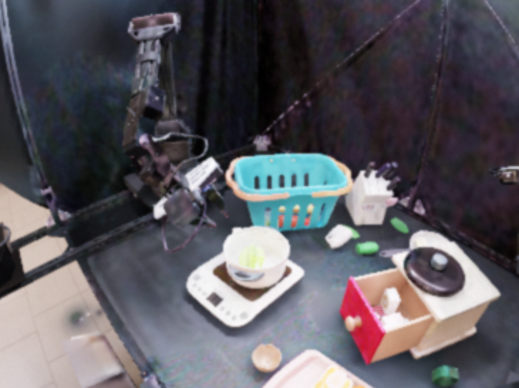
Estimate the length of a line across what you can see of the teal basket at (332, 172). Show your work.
True span ≈ 24.7 cm
Edges: (236, 195), (352, 188)
Apparent span = √((352 − 236)² + (195 − 188)²) = 116 px
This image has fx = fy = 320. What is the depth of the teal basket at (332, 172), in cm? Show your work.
Distance from the camera = focal length × true span ÷ apparent span = 320 × 24.7 ÷ 116 = 68.1 cm
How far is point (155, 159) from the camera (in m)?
0.504
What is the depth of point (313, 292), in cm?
59.0
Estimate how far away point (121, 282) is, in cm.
62.2
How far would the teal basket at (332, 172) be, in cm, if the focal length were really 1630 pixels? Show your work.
Distance from the camera = focal length × true span ÷ apparent span = 1630 × 24.7 ÷ 116 = 347.1 cm
